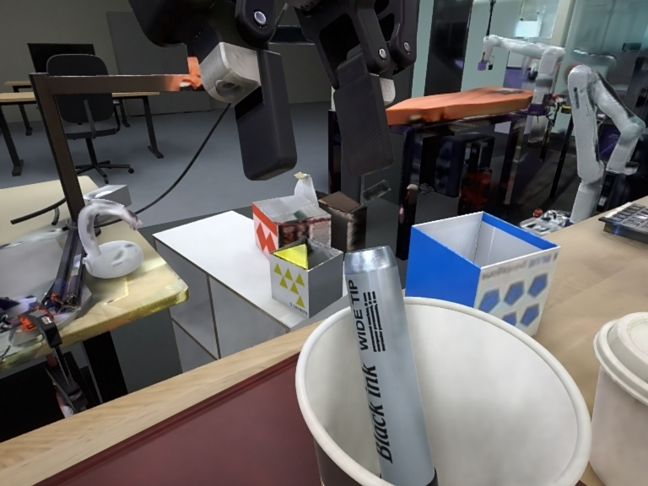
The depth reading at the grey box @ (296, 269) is 31.4 inches.
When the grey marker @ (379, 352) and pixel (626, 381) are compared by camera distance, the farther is pixel (626, 381).
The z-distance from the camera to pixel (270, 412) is 9.5 inches.
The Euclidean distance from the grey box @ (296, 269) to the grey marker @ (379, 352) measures 26.0 inches.
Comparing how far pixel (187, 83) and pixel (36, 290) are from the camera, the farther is pixel (187, 83).
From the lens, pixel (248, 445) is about 8.7 inches away.
